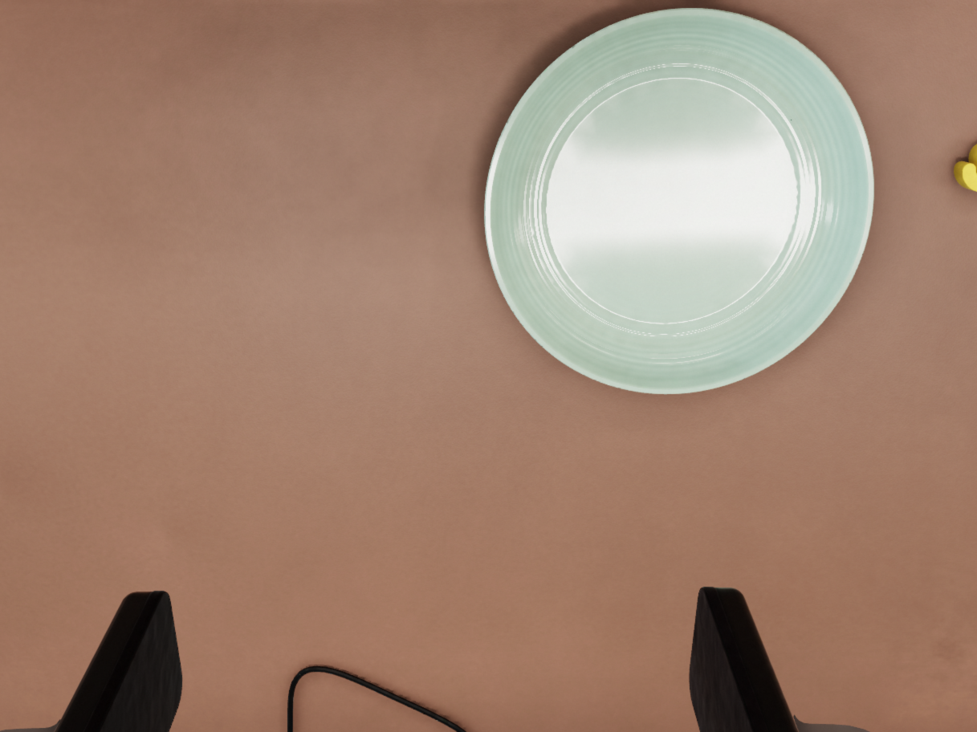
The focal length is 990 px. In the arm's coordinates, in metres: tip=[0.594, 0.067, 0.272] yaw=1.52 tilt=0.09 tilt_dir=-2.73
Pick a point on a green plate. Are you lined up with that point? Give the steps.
Green plate: pixel (748, 189)
Spot straight below the gripper: (489, 208)
Gap right in the image ≈ 0.139 m
Gap up in the image ≈ 0.007 m
Image right, in the arm's axes = (cos(yaw), sin(yaw)) = (cos(1.52), sin(1.52)) = (0.051, 0.999)
Image up, in the arm's axes = (-sin(yaw), cos(yaw)) = (-0.999, 0.051)
Move = gap right * image right + gap up * image up = 0.139 * (0.051, 0.999) + 0.007 * (-0.999, 0.051) = (0.000, 0.139) m
Target = tip + move = (0.594, 0.067) + (0.000, 0.139) = (0.594, 0.206) m
Distance to move = sqrt(0.000^2 + 0.139^2) = 0.139 m
Lined up (within 0.02 m)? 0.139 >= 0.02, so no
